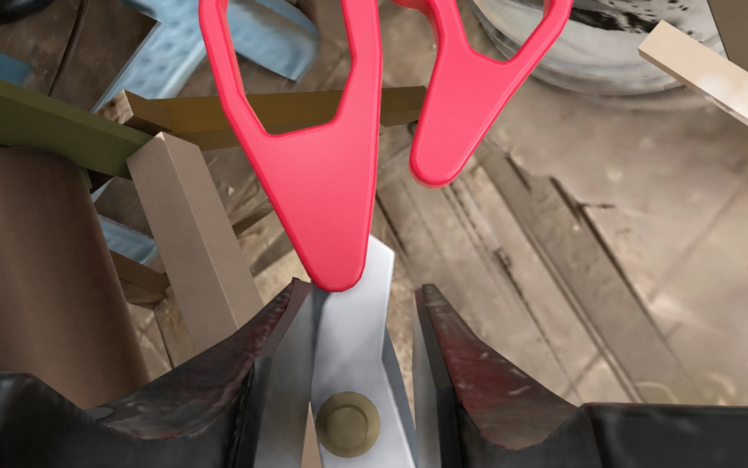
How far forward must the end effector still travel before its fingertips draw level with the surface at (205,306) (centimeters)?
Approximately 10.5 cm.

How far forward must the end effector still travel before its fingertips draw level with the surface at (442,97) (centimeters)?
Approximately 3.3 cm.

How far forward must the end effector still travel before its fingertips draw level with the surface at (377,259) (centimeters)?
Approximately 0.5 cm.

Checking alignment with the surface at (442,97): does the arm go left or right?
Confirmed: right.

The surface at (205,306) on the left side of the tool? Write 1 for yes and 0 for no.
1

